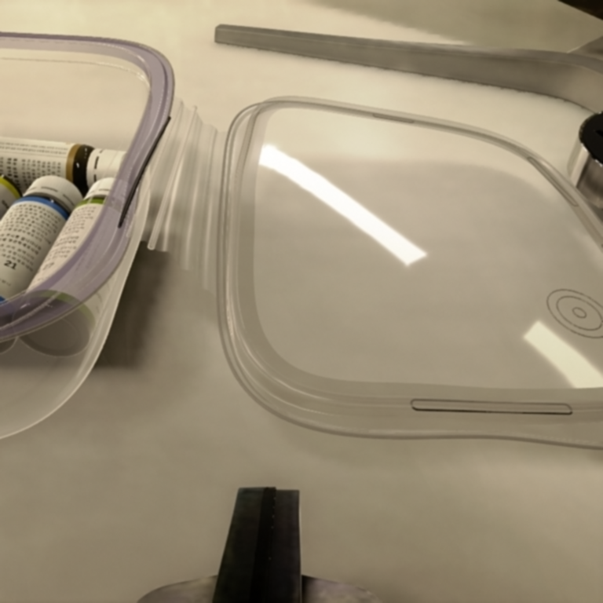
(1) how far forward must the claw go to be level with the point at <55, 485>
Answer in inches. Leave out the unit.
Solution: 1.7
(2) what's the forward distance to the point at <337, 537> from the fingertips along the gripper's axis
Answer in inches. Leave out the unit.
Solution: 1.3
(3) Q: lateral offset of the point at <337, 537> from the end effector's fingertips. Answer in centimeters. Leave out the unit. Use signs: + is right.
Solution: 1.5
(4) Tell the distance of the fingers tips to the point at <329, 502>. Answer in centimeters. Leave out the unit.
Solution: 4.5
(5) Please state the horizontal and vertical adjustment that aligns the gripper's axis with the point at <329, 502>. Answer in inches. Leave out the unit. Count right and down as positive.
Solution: (0.5, 0.5)
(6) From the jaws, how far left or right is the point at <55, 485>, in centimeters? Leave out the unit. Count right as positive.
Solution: -6.1
